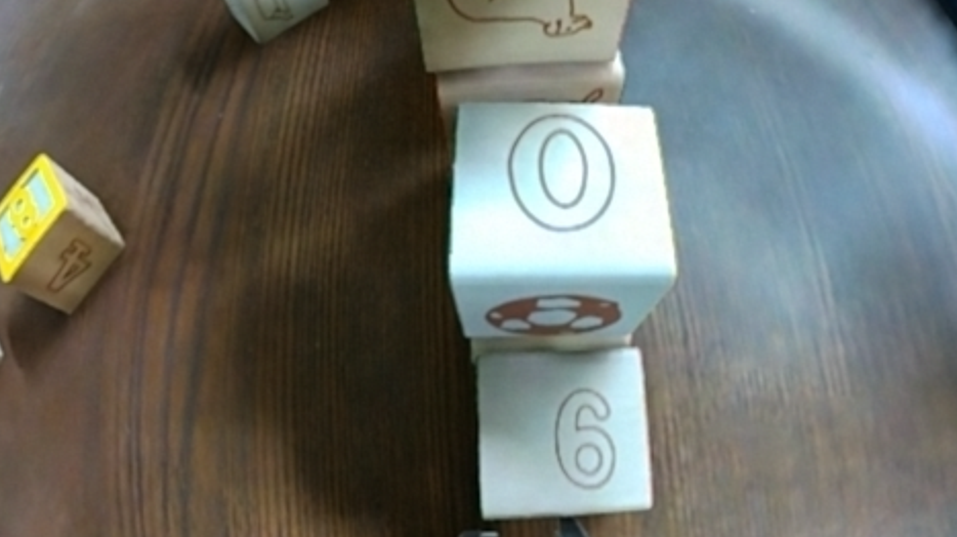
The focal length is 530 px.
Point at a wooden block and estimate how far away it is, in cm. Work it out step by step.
Pixel: (556, 175)
Edges: (451, 219), (669, 219)
Size in the image = 669 − 451 = 218 px
True size ≈ 3.0 cm
Distance from the camera = focal length × true size ÷ size in the image = 530 × 3.0 ÷ 218 = 7.3 cm
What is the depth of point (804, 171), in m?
0.14
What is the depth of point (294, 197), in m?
0.14
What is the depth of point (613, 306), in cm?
7.8
